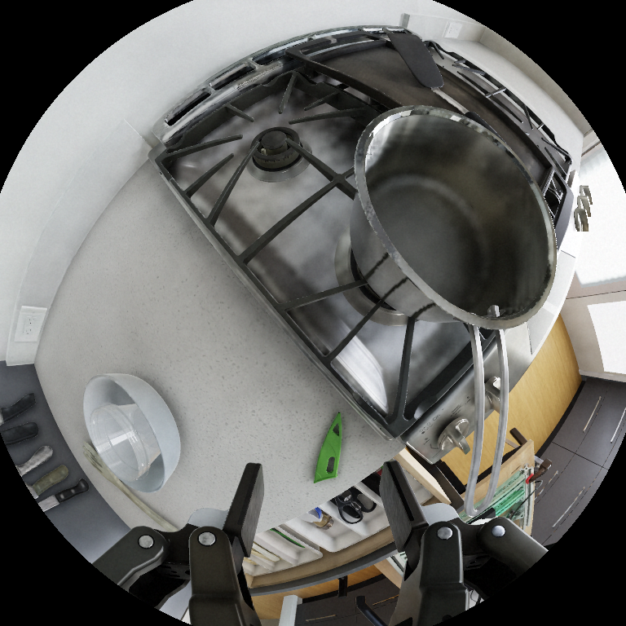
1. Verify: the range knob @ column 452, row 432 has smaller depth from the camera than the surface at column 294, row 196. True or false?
true
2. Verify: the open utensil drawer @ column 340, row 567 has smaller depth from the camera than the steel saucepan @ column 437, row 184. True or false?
false
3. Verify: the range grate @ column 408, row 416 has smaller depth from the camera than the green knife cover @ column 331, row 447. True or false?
true
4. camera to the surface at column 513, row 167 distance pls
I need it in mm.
116
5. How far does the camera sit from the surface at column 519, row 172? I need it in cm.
11.4
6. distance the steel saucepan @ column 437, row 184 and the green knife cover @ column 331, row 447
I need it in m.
0.326
